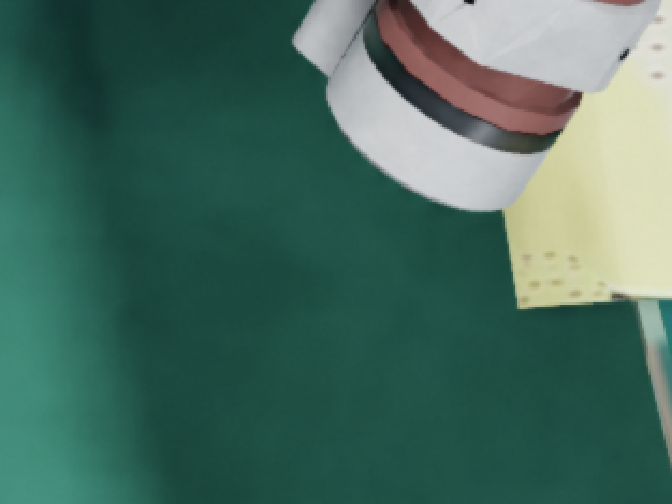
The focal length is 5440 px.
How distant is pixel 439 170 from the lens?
109.7 cm

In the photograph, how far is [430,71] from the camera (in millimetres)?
1090

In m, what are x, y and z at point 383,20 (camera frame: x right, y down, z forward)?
(0.010, -0.047, 1.100)

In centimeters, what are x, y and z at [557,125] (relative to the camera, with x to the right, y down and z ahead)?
(4.5, -2.6, 110.3)

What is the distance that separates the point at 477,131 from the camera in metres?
1.093

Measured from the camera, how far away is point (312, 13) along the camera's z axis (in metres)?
1.123

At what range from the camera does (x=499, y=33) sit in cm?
107.9

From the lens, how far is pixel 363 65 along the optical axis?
1102 mm

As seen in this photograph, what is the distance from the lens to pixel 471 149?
3.593 ft

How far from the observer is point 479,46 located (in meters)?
1.081

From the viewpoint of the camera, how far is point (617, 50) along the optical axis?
1.089 metres

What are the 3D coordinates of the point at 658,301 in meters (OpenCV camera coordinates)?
(0.079, 0.012, 1.337)
